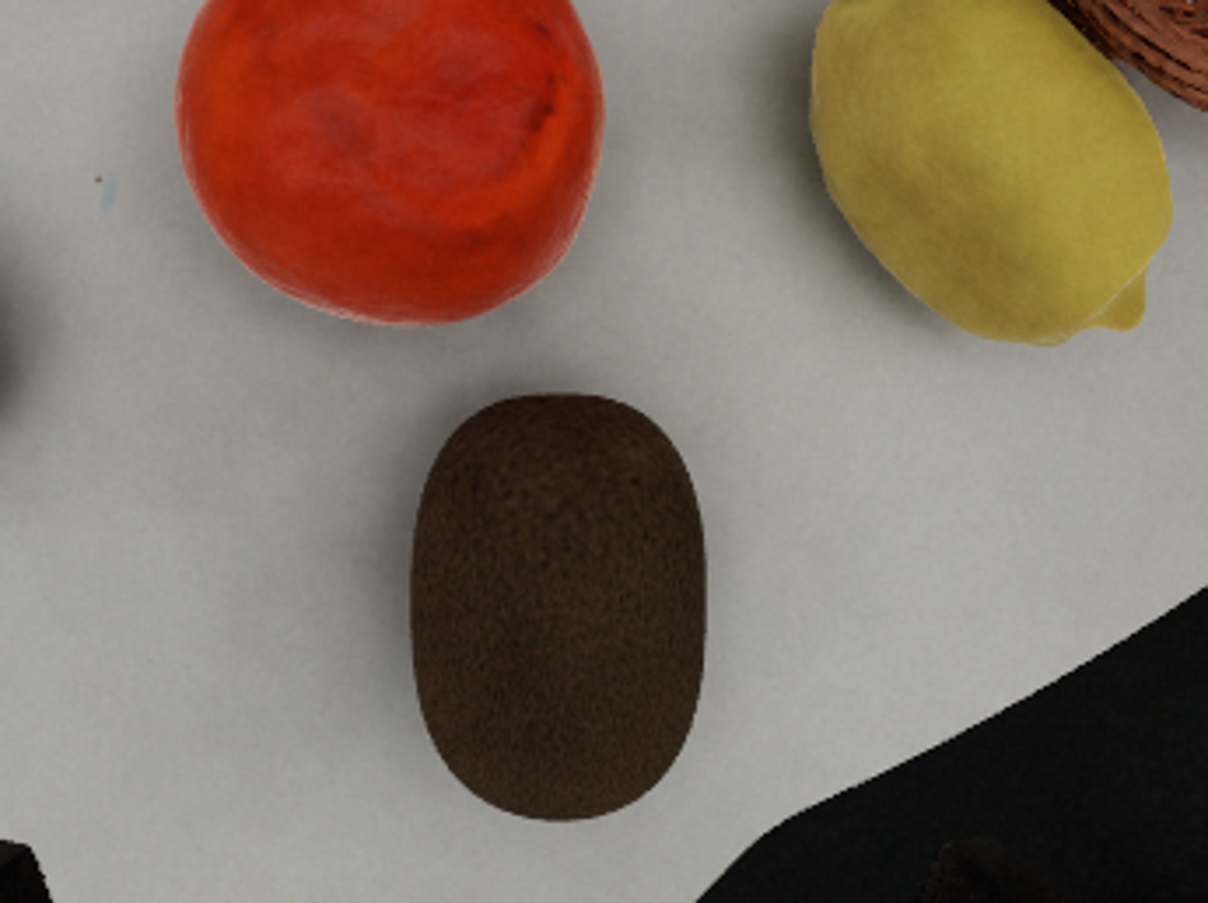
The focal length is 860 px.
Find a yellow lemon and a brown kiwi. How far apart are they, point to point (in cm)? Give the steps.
Yellow lemon: pixel (964, 173), depth ≈ 12.5 cm
Brown kiwi: pixel (530, 523), depth ≈ 12.9 cm
Offset across the image ≈ 9.7 cm
Depth offset = 12.9 - 12.5 = 0.4 cm
Distance = √(offset across the image² + depth offset²) = √(9.7² + 0.4²) = 9.7 cm
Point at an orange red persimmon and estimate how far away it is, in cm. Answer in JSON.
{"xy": [386, 124], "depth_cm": 11.2}
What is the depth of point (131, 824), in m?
0.183
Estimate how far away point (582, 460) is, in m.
0.130
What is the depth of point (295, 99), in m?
0.110
